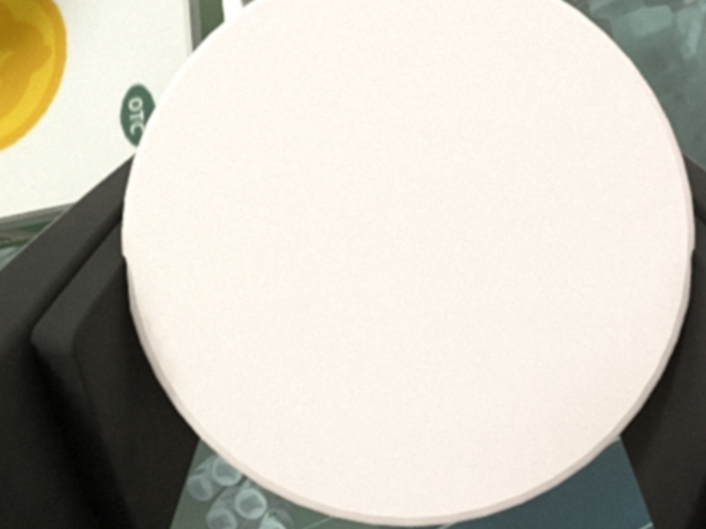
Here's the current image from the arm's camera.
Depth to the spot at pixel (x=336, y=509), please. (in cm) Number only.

4.4

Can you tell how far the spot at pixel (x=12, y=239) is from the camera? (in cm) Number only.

16.6

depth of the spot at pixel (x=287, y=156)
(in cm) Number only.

4.5

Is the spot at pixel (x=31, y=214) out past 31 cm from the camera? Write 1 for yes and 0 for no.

0

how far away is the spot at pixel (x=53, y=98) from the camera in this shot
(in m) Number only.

0.135

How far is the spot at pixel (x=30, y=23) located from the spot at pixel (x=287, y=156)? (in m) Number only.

0.124

